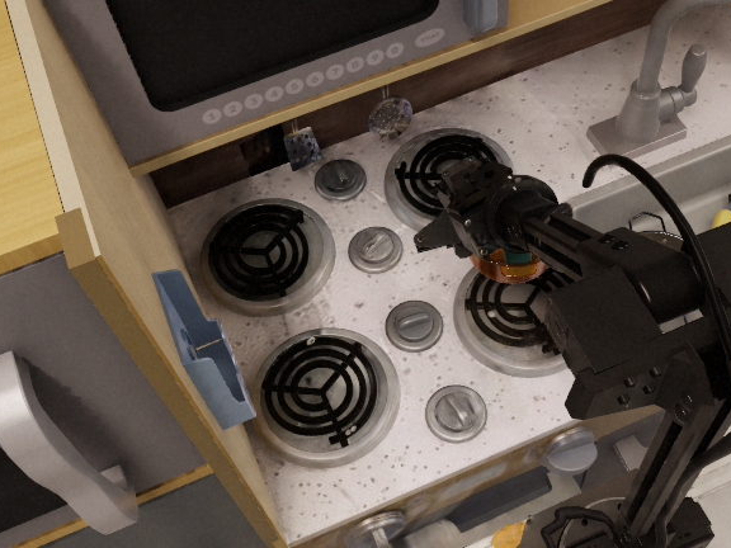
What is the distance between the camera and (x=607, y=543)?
578 millimetres

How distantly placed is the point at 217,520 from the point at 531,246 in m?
0.336

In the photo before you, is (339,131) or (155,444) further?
(339,131)

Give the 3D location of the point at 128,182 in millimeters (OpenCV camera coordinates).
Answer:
(-163, -64, 627)

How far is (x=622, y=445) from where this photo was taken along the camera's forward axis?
2.971ft

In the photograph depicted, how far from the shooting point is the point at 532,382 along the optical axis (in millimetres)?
807

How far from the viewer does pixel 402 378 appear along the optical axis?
32.35 inches

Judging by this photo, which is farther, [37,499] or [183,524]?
[183,524]

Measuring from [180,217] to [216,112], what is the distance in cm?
30.3

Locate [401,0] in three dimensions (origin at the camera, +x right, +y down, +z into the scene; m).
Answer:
(0.026, -0.197, 0.652)

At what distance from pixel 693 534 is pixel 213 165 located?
579mm

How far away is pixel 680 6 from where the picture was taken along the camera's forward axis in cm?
77.6

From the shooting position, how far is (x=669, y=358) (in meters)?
0.371

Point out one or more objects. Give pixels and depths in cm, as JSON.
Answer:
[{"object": "stove knob", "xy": [448, 410], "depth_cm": 78.8}, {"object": "panel knob", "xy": [572, 453], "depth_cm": 82.8}, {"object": "silver skimmer ladle", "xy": [380, 107], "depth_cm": 87.4}, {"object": "tap lever", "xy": [692, 74], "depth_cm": 87.6}]

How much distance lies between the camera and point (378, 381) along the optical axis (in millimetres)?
816

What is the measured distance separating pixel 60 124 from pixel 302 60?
27.6 centimetres

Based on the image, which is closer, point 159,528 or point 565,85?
point 159,528

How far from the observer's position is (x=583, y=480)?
0.978 meters
